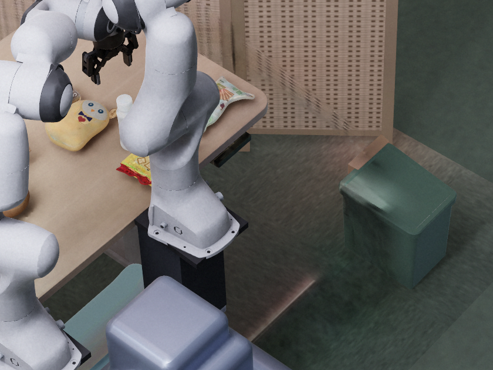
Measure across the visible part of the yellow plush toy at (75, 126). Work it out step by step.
Actual size: about 16.1 cm
Edge pixels: (53, 143), (104, 106)
Size in the image = sqrt((104 - 53)^2 + (143 - 106)^2) = 63 px
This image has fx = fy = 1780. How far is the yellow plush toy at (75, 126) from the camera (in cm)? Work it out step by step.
Depth = focal length * actual size / size in the image = 1780 * 16.1 / 63 = 454.9 cm
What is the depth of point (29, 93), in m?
3.540
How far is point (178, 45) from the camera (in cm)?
367.8
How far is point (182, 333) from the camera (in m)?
3.873
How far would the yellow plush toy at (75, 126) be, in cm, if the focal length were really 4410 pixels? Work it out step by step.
Depth = focal length * actual size / size in the image = 4410 * 16.1 / 63 = 1127.0 cm
